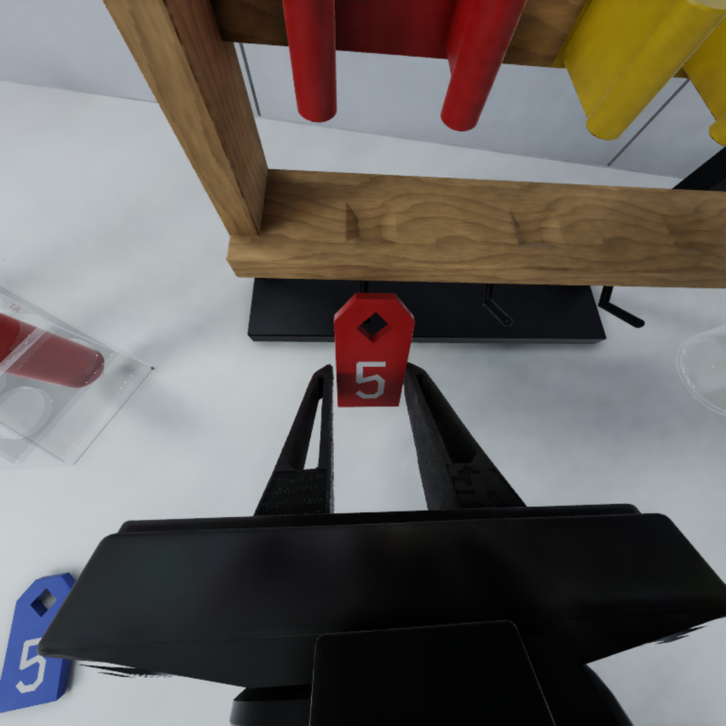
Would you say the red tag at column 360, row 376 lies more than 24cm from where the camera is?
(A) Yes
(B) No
(B) No

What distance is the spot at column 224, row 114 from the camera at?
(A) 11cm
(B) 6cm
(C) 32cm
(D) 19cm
(B) 6cm

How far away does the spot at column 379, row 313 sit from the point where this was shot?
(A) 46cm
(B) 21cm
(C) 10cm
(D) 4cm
(C) 10cm

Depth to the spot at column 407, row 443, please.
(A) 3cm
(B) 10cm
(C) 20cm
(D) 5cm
(C) 20cm

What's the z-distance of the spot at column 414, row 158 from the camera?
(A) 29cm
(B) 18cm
(A) 29cm

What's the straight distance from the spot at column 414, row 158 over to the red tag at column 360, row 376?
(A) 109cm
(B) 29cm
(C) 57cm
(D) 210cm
(B) 29cm

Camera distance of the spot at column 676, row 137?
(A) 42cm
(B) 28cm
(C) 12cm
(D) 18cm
(B) 28cm

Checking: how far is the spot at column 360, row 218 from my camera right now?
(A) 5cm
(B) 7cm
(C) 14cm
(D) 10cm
(D) 10cm

